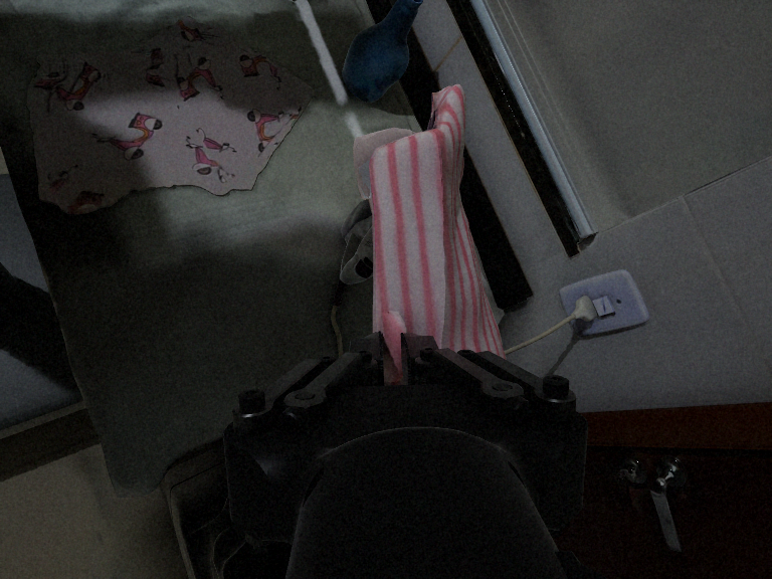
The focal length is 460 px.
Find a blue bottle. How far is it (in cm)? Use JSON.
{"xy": [379, 56], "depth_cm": 72.3}
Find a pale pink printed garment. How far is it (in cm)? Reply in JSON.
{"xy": [187, 105], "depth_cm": 66.3}
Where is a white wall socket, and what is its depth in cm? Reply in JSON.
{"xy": [625, 294], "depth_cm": 62.3}
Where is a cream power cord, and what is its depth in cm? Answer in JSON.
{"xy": [584, 310], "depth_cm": 65.6}
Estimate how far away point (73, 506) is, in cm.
116.9
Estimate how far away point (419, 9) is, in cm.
78.8
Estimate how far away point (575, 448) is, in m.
0.112
